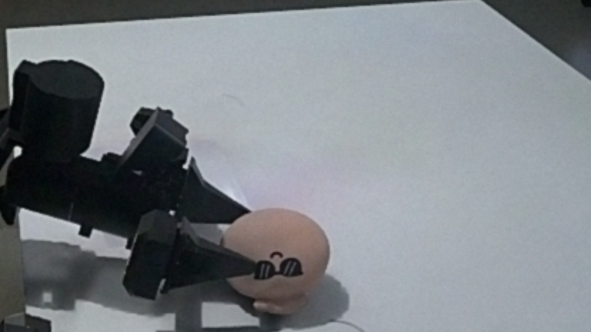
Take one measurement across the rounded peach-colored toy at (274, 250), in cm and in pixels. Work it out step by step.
Real span ≈ 8.9 cm
Opposite edges: (274, 208), (274, 313)
Span in pixels = 313 - 208 = 105 px
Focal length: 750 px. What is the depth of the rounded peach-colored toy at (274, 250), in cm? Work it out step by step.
Distance = focal length × real span / span in pixels = 750 × 8.9 / 105 = 63.6 cm
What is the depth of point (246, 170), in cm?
83.1
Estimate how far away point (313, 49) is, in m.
1.08
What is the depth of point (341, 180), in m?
0.82
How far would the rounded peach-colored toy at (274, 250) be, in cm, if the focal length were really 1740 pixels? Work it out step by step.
Distance = focal length × real span / span in pixels = 1740 × 8.9 / 105 = 147.5 cm
